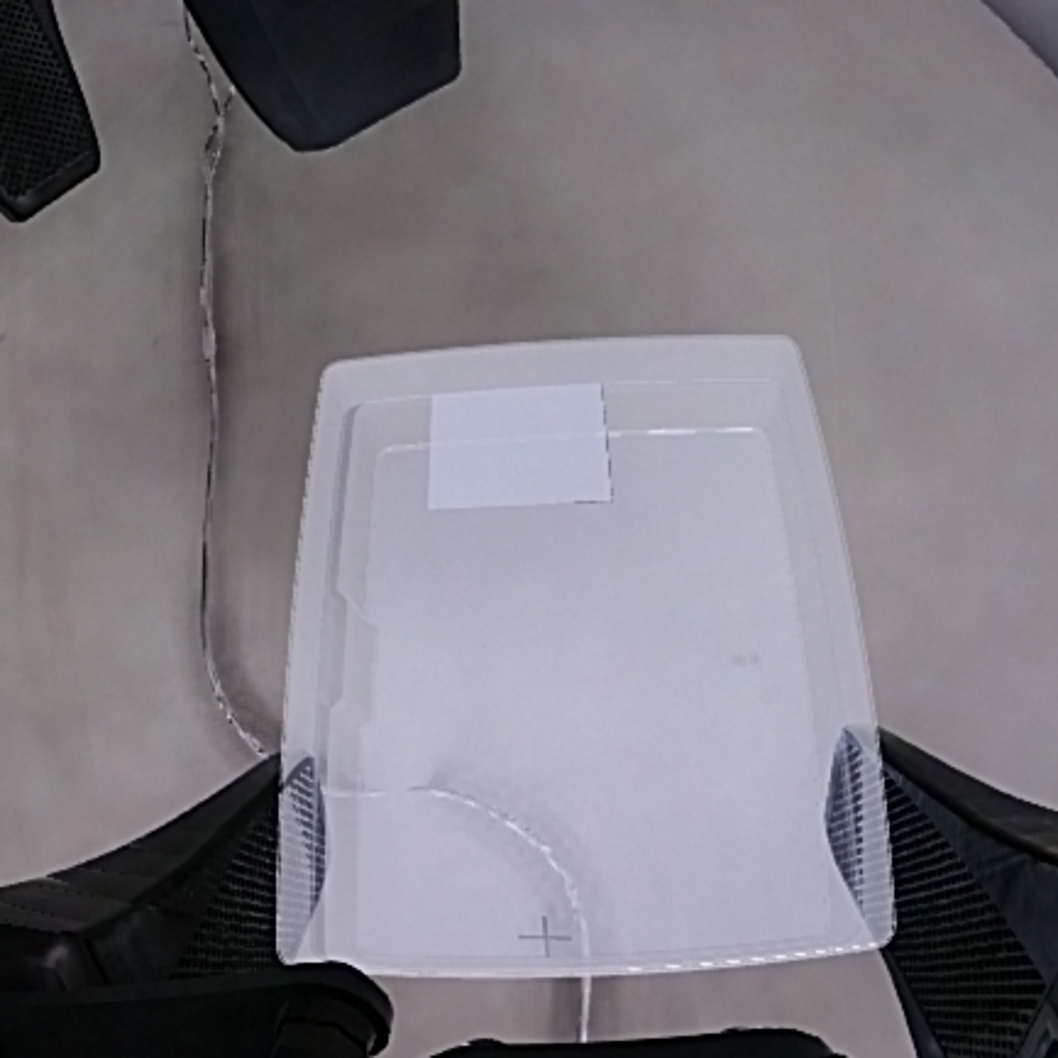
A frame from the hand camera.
depth to the translucent case at (570,722) ... 11 cm
estimated width of the translucent case at (570,722) ... 9 cm
